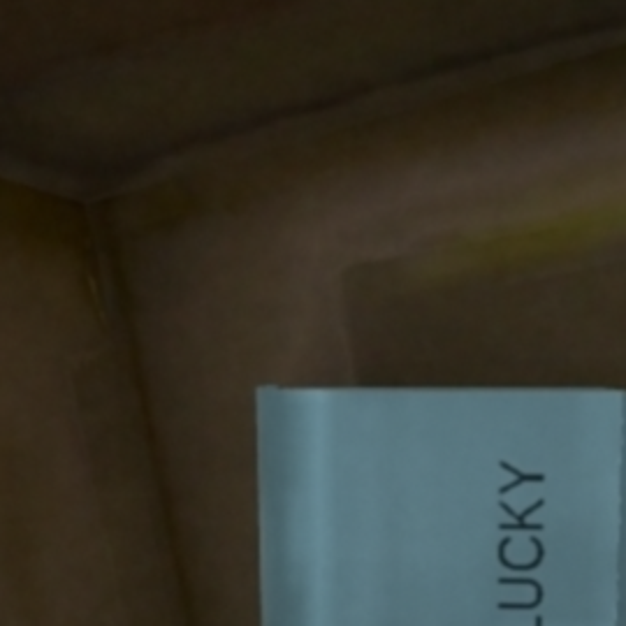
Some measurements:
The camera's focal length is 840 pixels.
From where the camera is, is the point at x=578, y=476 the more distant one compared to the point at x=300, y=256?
No
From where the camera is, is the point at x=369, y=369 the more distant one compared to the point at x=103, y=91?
Yes
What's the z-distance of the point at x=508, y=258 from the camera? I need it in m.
From the viewpoint of this photo, the point at x=508, y=258 is 0.154 m away.
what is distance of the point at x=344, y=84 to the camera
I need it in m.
Along the camera's viewing axis, the point at x=344, y=84 is 0.150 m out.
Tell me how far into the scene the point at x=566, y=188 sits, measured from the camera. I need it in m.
The photo places the point at x=566, y=188 at a depth of 0.150 m.
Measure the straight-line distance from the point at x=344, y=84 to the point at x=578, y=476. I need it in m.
The actual distance between the point at x=344, y=84 and the point at x=578, y=476 is close to 0.077 m.
